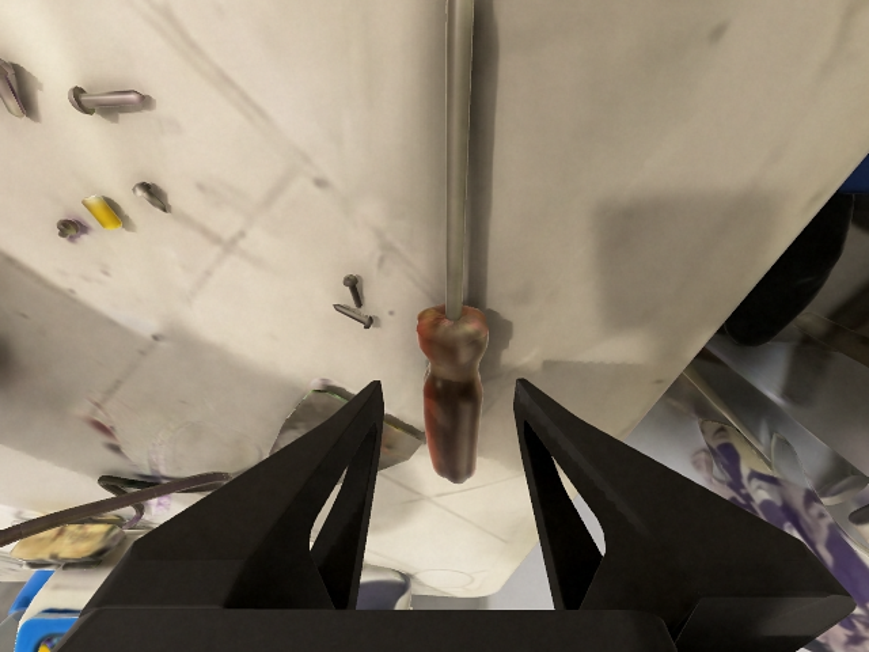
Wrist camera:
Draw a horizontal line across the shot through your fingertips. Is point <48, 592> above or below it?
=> Below
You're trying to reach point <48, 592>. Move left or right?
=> Left
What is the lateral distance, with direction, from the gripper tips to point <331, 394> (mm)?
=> 54 millimeters to the left
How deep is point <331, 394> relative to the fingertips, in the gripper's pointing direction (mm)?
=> Approx. 25 millimeters
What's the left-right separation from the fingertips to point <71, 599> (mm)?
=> 275 millimeters to the left
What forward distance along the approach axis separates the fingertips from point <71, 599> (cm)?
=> Approx. 1.2 centimeters
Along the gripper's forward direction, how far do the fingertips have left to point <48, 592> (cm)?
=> Approx. 1.6 centimeters
